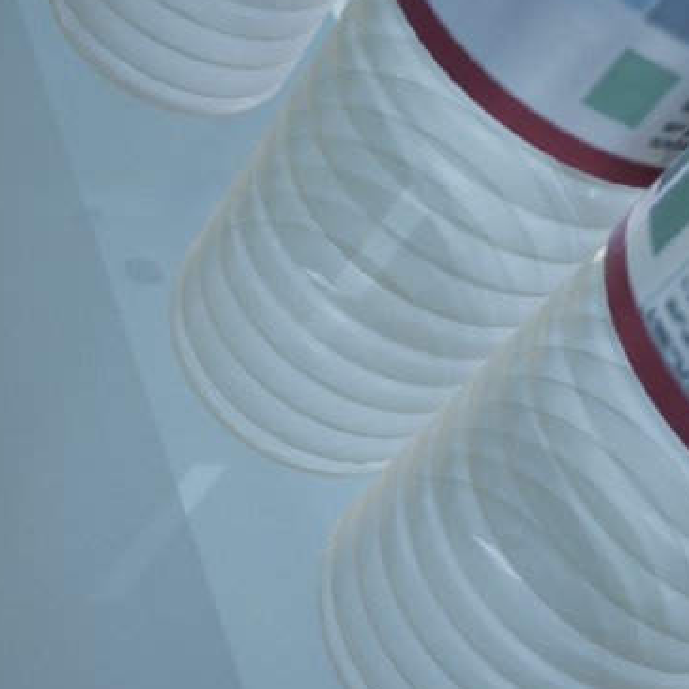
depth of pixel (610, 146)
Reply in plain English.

It's about 0.190 meters away.

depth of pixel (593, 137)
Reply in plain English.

It's about 0.189 meters away.

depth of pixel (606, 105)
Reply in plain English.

It's about 0.185 meters away.

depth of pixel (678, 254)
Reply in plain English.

It's about 0.166 meters away.

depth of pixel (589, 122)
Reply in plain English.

It's about 0.187 meters away.

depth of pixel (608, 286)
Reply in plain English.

It's about 0.178 meters away.

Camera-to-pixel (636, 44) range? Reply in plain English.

Depth: 0.177 meters.

